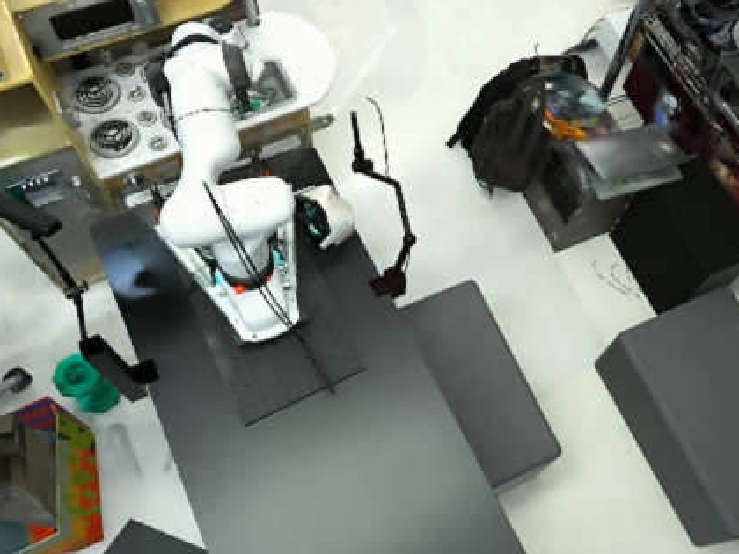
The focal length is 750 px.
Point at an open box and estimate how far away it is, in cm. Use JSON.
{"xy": [7, 466], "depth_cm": 209.5}
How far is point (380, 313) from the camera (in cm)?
185.6
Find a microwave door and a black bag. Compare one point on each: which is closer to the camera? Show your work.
Microwave door: at (109, 21), depth ≈ 195.6 cm
Black bag: at (505, 150), depth ≈ 258.1 cm
Comparison: 195.6 < 258.1
Answer: microwave door
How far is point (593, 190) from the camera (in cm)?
240.7
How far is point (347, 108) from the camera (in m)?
2.967
